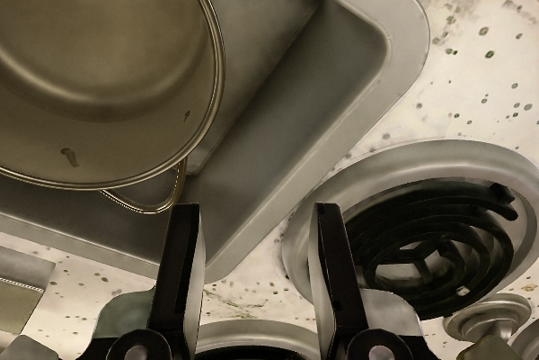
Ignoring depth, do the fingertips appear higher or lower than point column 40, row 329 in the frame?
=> higher
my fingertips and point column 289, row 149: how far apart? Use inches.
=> 3
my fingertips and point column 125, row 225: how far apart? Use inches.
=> 5
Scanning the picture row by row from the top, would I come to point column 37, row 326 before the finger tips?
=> no
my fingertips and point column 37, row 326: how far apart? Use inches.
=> 9
